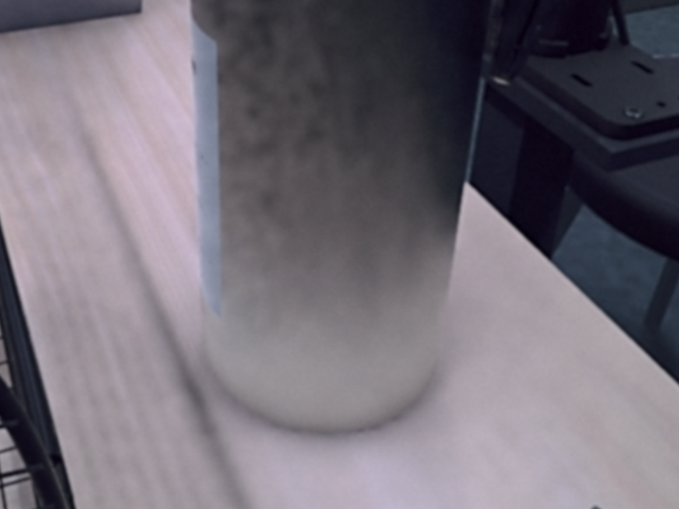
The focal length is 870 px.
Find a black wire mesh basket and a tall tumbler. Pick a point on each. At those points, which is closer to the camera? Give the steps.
Black wire mesh basket: pixel (52, 481), depth: about 16.3 cm
Tall tumbler: pixel (345, 136), depth: about 23.0 cm
Compare the depths: 16.3 < 23.0
Answer: black wire mesh basket
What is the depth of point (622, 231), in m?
0.753
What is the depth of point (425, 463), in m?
0.281
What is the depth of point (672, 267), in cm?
109.3
